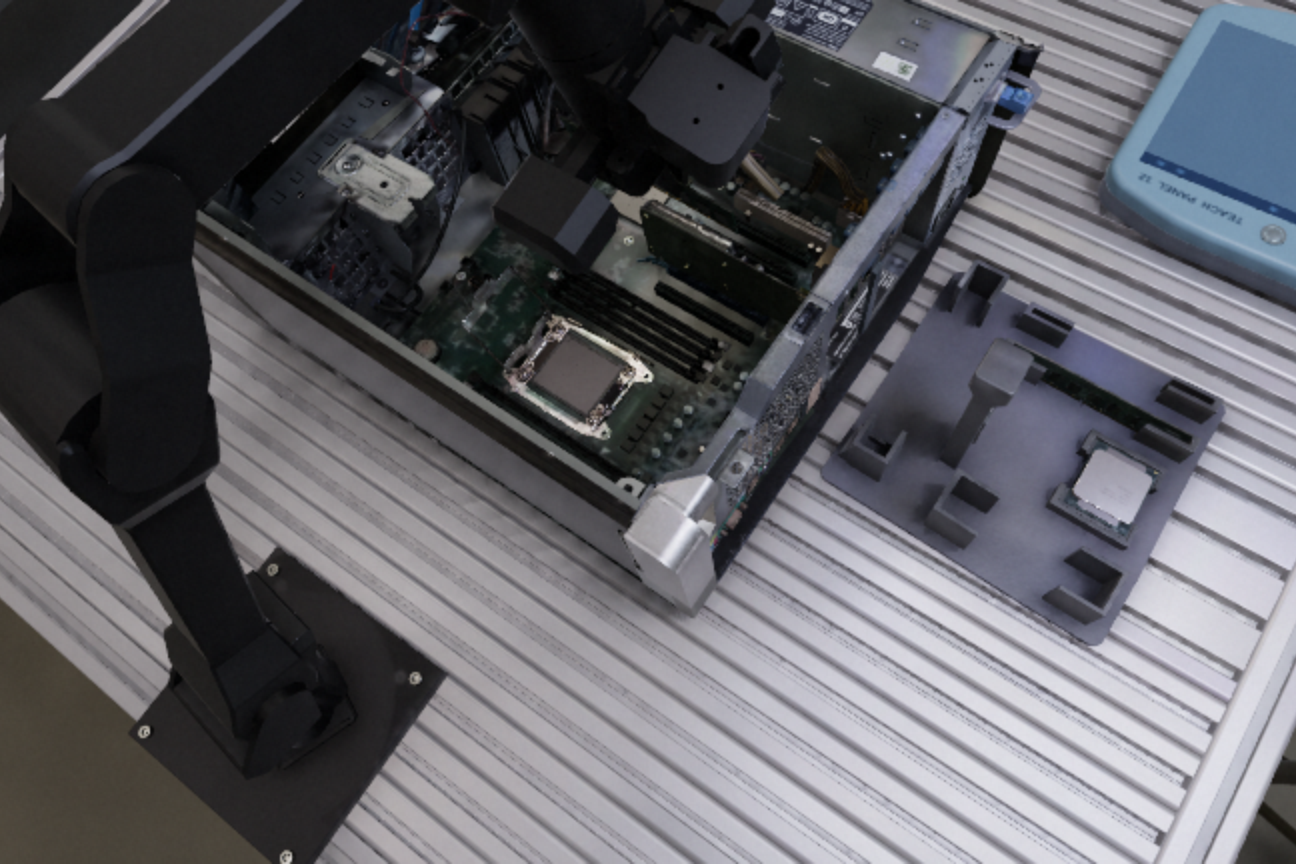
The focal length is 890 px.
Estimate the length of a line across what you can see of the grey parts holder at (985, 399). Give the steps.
Actual size ≈ 21.9 cm
Opposite edges: (894, 362), (1163, 527)
Size in pixels = √((1163 - 894)² + (527 - 362)²) = 316 px
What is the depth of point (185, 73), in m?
0.277
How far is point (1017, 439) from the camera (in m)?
0.659
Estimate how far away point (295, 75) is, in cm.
29.7
